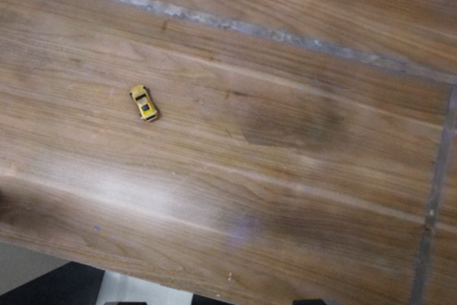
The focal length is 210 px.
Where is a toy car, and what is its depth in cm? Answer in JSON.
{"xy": [144, 105], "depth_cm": 35.6}
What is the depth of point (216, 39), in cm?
38.2
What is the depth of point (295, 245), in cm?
36.3
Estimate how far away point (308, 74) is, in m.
0.38
